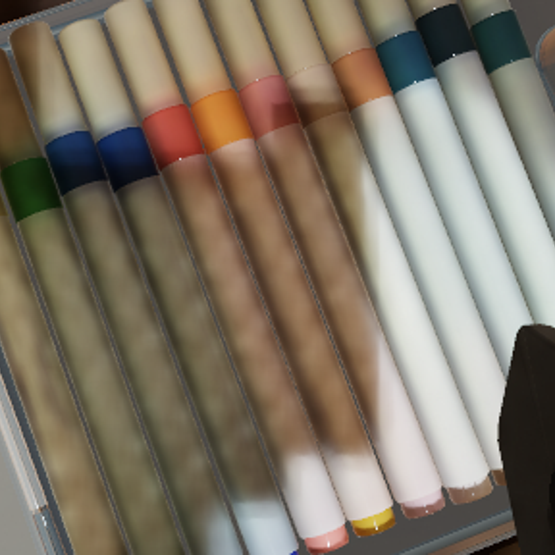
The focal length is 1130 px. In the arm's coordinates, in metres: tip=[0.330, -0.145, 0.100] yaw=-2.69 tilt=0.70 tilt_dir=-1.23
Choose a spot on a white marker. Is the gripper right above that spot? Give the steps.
White marker: pixel (261, 394)
Going straight down, the gripper lands at: (52, 410)
Error right in the image ≈ 0.044 m
Error up in the image ≈ 0.004 m
Image right, in the arm's axes = (cos(yaw), sin(yaw)) = (cos(-2.69), sin(-2.69)) = (-0.900, -0.436)
Image up, in the arm's axes = (-sin(yaw), cos(yaw)) = (0.436, -0.900)
Move = error right * image right + error up * image up = 0.044 * (-0.900, -0.436) + 0.004 * (0.436, -0.900) = (-0.038, -0.023) m
New position = tip + move = (0.330, -0.145) + (-0.038, -0.023) = (0.292, -0.168) m
Length of the move = sqrt((-0.038)^2 + (-0.023)^2) = 0.044 m
Lined up (within 0.02 m)? 0.044 >= 0.02, so no
